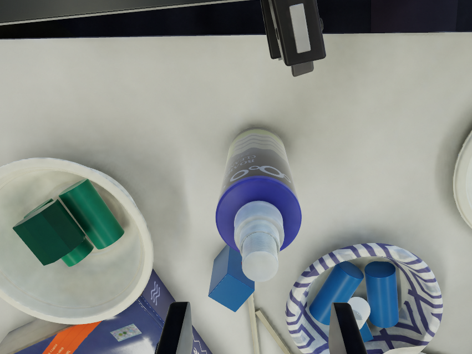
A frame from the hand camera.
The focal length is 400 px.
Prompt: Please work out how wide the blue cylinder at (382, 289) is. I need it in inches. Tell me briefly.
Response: 1.1 in

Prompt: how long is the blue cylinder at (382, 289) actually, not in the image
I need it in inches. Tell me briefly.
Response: I'd say 2.6 in.

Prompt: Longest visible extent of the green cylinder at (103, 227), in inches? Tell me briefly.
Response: I'd say 2.5 in.

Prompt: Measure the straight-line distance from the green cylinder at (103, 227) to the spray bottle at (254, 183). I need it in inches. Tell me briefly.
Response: About 7.6 in.

